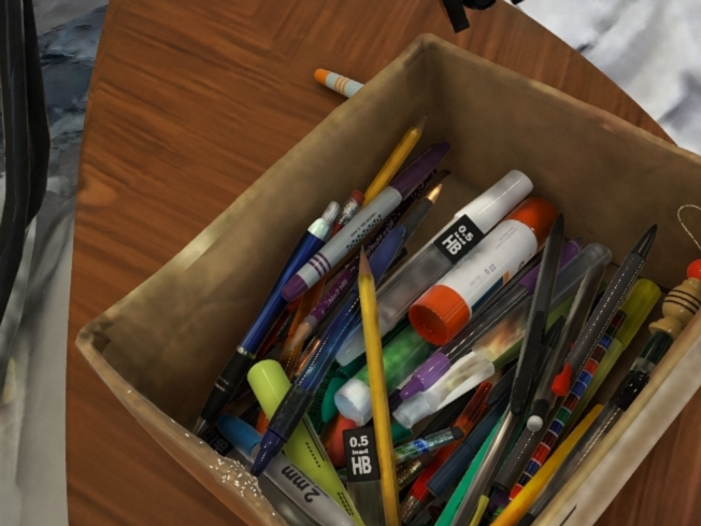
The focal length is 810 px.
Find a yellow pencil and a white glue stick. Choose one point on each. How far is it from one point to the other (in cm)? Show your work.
Yellow pencil: pixel (378, 380), depth ≈ 37.1 cm
White glue stick: pixel (469, 288), depth ≈ 39.7 cm
Offset in the image plane ≈ 6.0 cm
Depth offset = 39.7 - 37.1 = 2.6 cm
Straight-line distance = √(offset in the image plane² + depth offset²) = √(6.0² + 2.6²) = 6.5 cm
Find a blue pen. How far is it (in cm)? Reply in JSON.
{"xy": [311, 378], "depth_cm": 36.9}
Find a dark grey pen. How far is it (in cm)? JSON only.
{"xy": [545, 289], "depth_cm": 39.0}
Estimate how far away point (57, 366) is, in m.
0.877
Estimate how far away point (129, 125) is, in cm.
56.7
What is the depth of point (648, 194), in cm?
38.7
